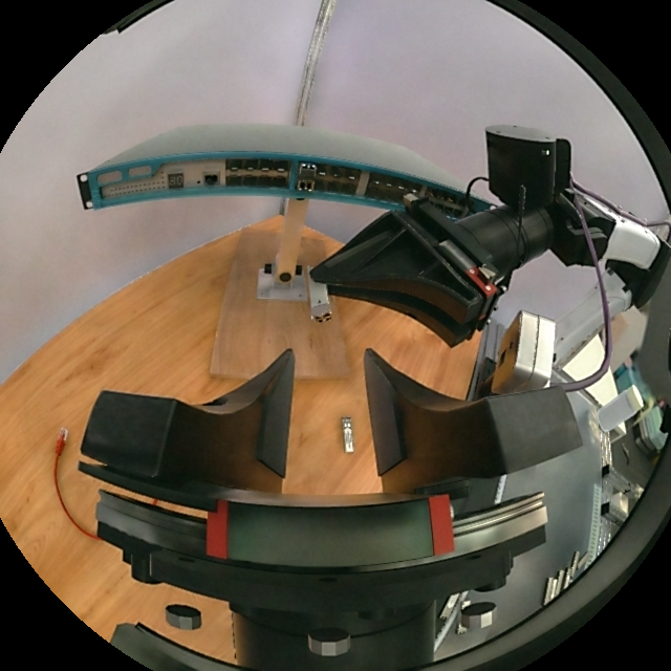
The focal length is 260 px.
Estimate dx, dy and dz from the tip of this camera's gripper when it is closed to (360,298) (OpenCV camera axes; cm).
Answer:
(2.2, -3.4, 5.3)

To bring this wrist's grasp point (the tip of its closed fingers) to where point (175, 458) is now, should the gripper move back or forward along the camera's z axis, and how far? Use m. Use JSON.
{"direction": "back", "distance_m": 0.111}

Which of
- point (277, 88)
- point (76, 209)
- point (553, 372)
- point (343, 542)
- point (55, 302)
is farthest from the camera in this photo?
point (553, 372)

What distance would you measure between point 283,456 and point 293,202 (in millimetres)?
354

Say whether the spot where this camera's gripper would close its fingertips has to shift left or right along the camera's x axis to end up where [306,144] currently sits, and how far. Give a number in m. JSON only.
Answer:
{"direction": "left", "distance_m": 0.028}

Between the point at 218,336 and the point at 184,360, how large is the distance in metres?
0.072

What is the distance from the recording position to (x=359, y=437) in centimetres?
36.5

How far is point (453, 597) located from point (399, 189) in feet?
1.682

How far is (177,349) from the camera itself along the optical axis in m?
0.390

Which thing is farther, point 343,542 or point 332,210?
point 332,210

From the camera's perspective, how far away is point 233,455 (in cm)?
5.6

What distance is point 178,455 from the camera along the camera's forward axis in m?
0.033

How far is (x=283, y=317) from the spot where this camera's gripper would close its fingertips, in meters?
0.343

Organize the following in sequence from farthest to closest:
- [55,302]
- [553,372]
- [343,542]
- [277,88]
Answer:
[553,372]
[277,88]
[55,302]
[343,542]

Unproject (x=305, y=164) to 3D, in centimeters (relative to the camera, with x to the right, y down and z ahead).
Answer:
(-2.6, -15.0, 19.6)

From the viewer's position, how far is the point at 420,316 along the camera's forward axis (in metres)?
0.184

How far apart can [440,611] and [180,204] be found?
2.972ft

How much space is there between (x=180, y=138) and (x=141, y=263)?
1.276 ft

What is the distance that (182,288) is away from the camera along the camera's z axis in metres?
0.483

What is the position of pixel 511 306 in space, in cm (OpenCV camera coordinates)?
(49.0, -8.0, 61.9)

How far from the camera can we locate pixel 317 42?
394 millimetres

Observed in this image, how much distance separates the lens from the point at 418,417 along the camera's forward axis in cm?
6.5

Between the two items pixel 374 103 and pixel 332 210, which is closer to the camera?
pixel 374 103

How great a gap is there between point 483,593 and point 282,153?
601mm

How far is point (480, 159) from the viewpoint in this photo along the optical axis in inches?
17.96

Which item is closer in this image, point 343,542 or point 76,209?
point 343,542

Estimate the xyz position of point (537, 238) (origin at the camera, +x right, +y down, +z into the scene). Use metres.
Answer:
(0.163, -0.078, 0.159)
